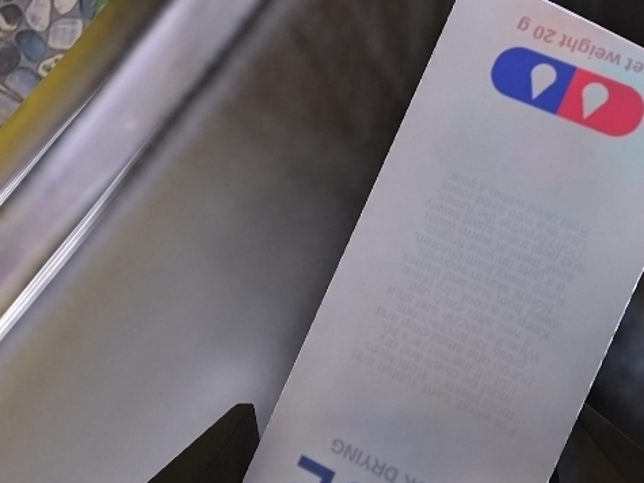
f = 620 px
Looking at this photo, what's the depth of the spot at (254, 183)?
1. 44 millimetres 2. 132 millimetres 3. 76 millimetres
2

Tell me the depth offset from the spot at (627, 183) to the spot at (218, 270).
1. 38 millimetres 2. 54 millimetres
1

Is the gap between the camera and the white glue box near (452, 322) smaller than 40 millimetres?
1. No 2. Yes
1

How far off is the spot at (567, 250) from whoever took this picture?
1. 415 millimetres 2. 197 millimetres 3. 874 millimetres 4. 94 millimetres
4

